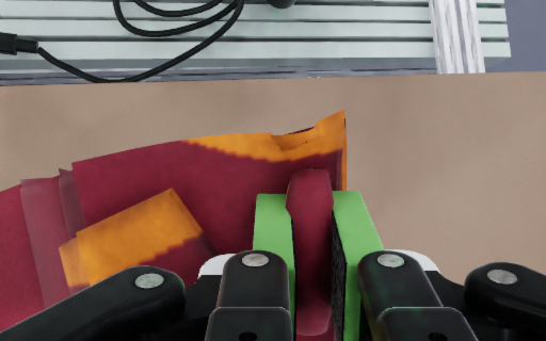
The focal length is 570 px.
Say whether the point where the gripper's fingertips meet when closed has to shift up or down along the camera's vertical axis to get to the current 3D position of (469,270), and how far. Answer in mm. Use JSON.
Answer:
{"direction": "down", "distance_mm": 64}

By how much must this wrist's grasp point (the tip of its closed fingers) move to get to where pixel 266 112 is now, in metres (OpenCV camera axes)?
(-0.015, -0.061, 0.295)

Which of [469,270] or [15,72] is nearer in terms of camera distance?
[469,270]

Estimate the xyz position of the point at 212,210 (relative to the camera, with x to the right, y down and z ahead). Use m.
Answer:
(-0.016, 0.011, 0.152)

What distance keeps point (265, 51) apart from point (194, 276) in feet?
1.50

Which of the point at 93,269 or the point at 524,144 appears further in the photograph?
the point at 524,144

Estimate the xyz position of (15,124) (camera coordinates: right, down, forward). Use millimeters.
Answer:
(-182, -33, 406)

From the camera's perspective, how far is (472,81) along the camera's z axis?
1.603 feet

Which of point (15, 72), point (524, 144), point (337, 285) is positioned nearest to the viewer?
point (337, 285)

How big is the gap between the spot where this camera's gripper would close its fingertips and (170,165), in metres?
0.04

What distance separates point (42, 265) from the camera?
0.28 meters

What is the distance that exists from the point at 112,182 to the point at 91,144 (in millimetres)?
276

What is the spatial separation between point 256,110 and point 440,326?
0.38 metres

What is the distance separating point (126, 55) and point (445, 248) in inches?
13.40

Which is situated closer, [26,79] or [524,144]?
[524,144]

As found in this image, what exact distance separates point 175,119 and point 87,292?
0.34 meters

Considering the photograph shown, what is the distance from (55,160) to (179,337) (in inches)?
13.48

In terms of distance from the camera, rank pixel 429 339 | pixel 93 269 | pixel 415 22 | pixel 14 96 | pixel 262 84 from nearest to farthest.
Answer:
pixel 429 339, pixel 93 269, pixel 14 96, pixel 262 84, pixel 415 22

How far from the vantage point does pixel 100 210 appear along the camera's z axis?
15.6cm

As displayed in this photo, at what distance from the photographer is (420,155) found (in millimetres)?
469

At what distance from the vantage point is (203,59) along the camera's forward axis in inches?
22.42

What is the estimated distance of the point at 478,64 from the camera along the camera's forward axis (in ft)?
1.98

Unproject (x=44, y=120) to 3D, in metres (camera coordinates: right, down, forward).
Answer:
(-0.163, -0.035, 0.410)

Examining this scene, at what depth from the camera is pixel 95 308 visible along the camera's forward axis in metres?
0.09

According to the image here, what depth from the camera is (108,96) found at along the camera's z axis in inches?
16.62

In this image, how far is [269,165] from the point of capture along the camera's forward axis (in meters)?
0.14

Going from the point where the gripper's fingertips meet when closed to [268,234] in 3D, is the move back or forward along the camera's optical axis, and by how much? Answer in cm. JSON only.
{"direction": "back", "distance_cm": 2.8}
